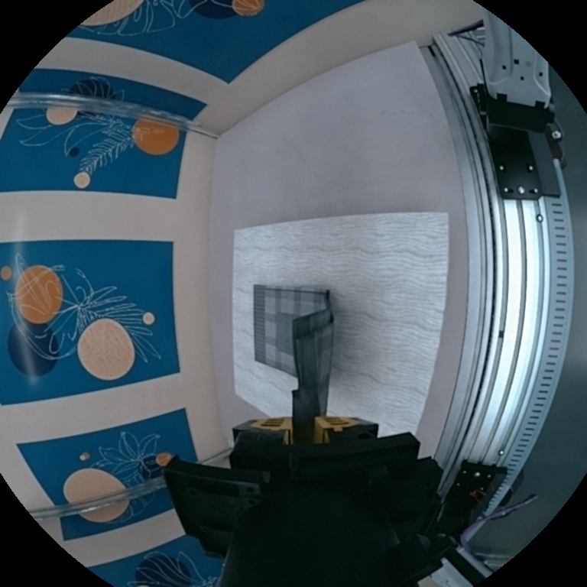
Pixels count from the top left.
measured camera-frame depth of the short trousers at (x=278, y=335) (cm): 37.6
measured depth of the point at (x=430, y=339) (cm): 23.0
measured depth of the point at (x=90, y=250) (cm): 44.7
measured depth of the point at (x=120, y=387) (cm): 51.3
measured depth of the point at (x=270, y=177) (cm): 51.9
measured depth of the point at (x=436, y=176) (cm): 28.6
